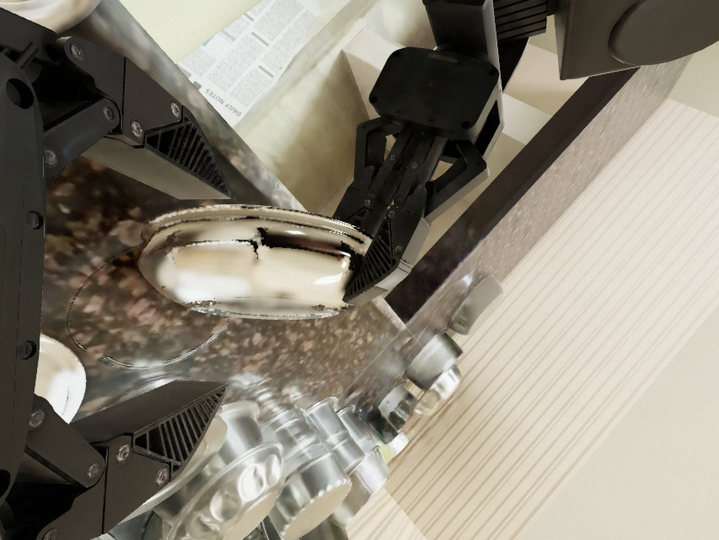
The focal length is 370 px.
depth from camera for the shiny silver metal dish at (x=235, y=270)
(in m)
Its depth is about 0.219m.
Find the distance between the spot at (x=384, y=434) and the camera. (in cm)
Its depth is about 120.9cm.
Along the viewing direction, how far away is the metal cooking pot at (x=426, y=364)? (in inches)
Its depth is about 50.0in.
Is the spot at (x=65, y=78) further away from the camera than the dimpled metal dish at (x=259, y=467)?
no
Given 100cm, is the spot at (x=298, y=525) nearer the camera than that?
yes
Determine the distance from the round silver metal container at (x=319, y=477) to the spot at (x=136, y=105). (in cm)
The distance is about 64.1cm.
